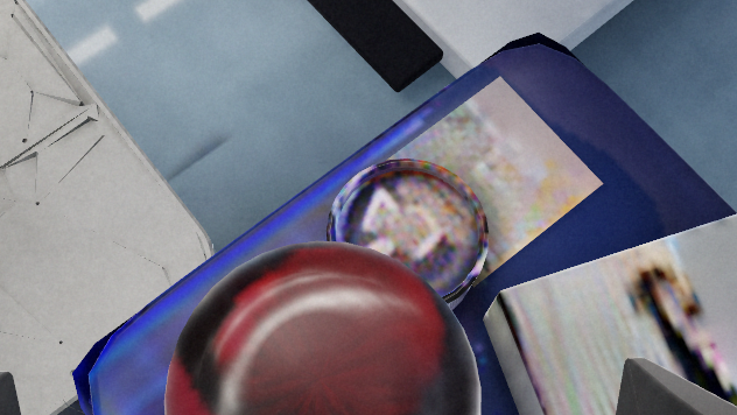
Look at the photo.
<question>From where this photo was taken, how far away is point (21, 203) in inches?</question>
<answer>roughly 26.4 in</answer>
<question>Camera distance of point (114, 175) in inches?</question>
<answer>roughly 26.8 in</answer>
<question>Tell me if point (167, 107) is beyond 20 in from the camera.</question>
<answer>yes</answer>
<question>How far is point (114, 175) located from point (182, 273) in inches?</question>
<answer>roughly 3.9 in</answer>
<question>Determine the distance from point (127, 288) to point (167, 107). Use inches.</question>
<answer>roughly 15.0 in</answer>
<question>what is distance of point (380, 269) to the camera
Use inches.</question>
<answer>roughly 7.5 in</answer>
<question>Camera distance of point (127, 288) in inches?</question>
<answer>roughly 25.5 in</answer>
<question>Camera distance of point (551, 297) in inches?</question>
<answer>roughly 13.6 in</answer>
